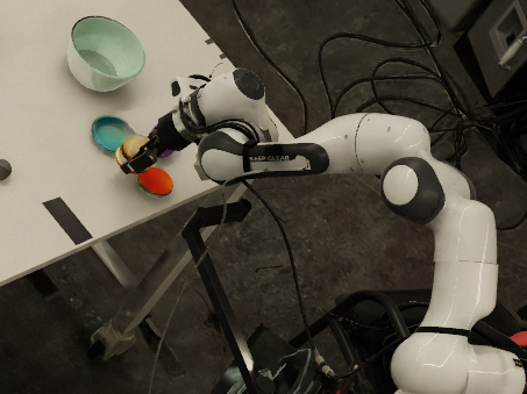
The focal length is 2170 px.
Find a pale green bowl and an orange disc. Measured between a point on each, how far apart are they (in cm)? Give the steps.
Pale green bowl: pixel (92, 44), depth ≈ 443.2 cm
Orange disc: pixel (148, 181), depth ≈ 425.9 cm
Offset in the image plane ≈ 30.3 cm
Depth offset = 443.2 - 425.9 = 17.3 cm
Distance = √(offset in the image plane² + depth offset²) = √(30.3² + 17.3²) = 34.9 cm
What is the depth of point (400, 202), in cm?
373.3
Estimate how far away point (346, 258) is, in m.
5.565
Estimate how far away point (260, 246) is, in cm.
545.8
